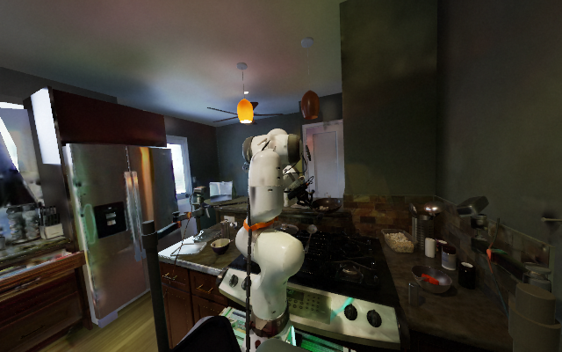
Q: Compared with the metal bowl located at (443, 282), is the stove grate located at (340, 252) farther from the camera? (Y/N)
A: Y.
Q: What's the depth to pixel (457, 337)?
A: 50.9 centimetres, roughly.
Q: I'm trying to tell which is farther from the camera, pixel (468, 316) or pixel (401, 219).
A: The more distant is pixel (401, 219).
